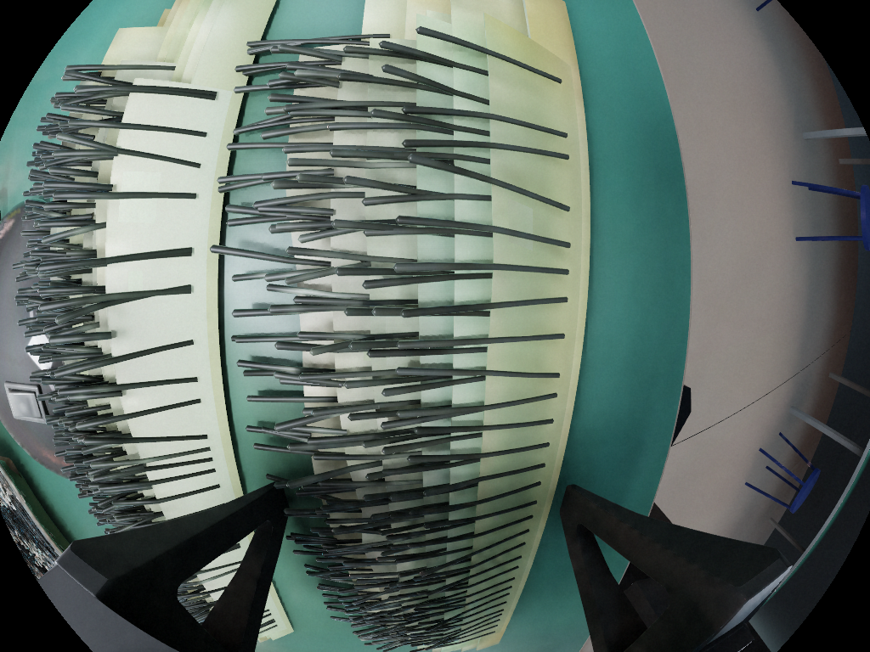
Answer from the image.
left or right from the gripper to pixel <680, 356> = right
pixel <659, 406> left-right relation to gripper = right
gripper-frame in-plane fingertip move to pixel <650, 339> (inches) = right 3 and up 2
